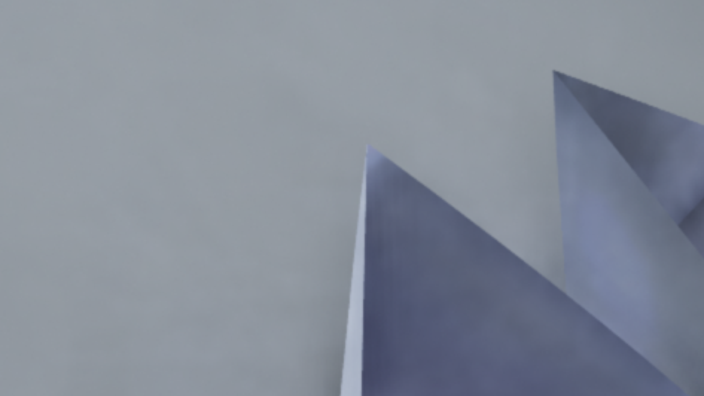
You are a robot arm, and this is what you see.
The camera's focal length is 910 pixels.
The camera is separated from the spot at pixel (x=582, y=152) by 0.159 m.
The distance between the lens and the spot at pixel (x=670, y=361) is 0.179 m.
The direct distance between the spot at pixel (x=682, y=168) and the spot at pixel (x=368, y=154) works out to 0.114 m.
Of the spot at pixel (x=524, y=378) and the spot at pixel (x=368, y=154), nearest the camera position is the spot at pixel (x=368, y=154).
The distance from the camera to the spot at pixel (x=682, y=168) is 0.207 m.
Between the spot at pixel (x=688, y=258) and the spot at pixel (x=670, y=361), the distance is 0.032 m.
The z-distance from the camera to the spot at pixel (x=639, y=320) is 0.178 m.
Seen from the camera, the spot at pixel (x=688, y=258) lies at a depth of 0.157 m.
